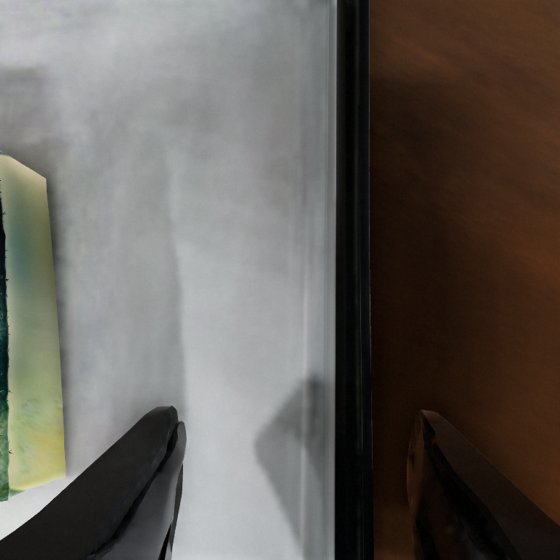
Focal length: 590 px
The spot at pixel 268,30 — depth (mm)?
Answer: I'd say 127 millimetres.
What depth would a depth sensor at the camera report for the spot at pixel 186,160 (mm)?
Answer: Estimated at 125 millimetres.
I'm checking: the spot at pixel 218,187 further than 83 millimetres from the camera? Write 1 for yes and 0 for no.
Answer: 1
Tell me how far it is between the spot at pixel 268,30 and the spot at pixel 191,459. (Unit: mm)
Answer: I get 91 millimetres.
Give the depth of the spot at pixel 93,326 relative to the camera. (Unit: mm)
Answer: The depth is 122 millimetres.
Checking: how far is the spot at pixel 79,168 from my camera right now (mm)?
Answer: Roughly 130 millimetres.
